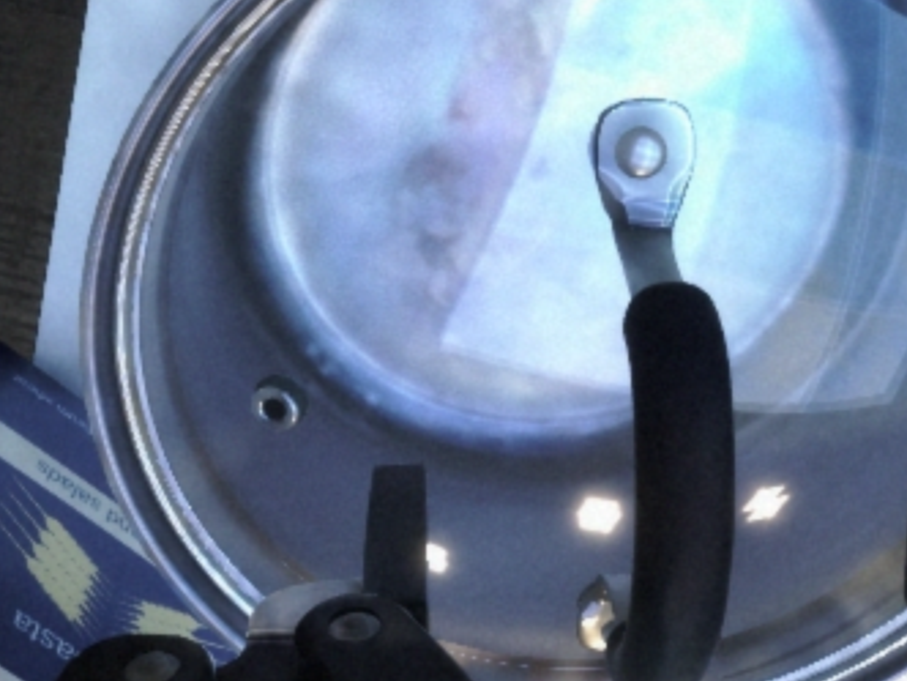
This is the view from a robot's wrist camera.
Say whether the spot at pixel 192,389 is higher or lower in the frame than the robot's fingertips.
Higher.
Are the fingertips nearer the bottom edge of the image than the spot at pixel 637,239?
Yes.
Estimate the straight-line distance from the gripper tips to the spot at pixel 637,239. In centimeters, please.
3.8 cm.
